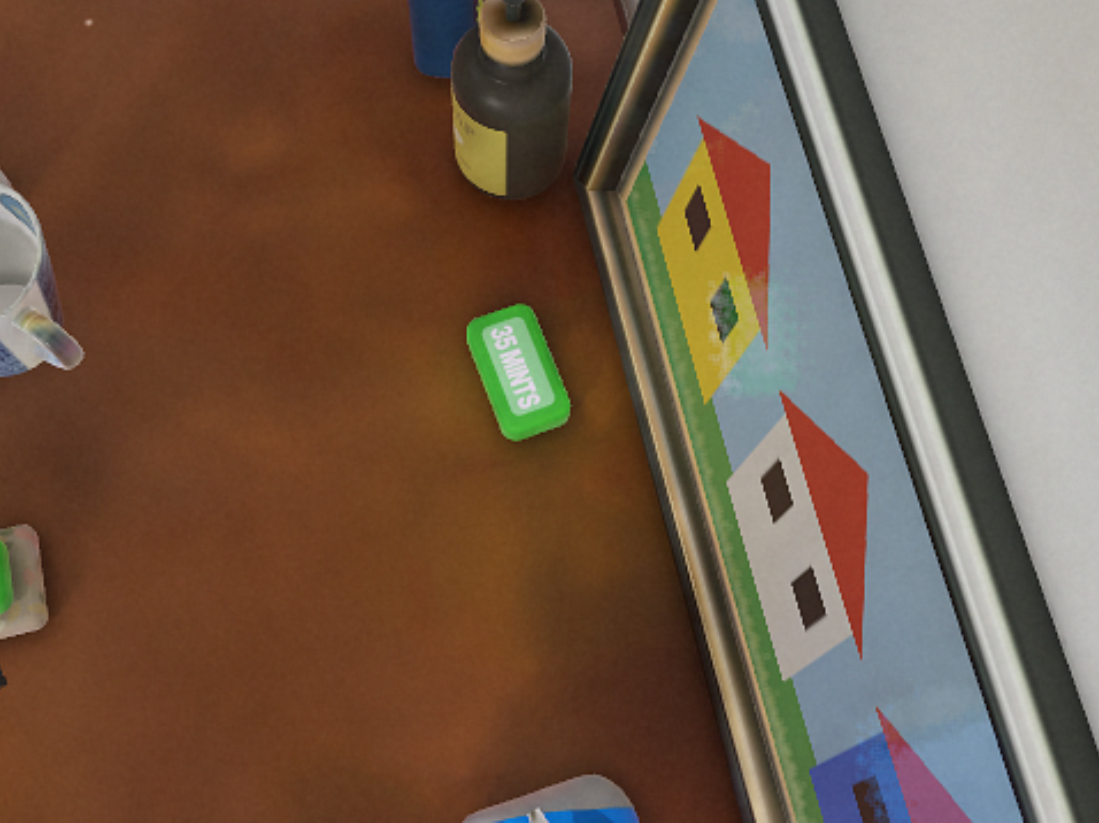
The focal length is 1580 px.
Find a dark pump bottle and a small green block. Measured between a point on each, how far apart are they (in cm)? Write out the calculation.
Dark pump bottle: pixel (511, 102), depth: about 94.4 cm
Small green block: pixel (518, 385), depth: about 98.0 cm
Offset in the image plane: about 17.1 cm
Depth offset = 98.0 - 94.4 = 3.6 cm
Straight-line distance = sqrt(offset in the image plane^2 + depth offset^2) = sqrt(17.1^2 + 3.6^2) = 17.5 cm
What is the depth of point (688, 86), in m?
0.876
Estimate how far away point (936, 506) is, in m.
0.628
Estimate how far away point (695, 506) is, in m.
0.946
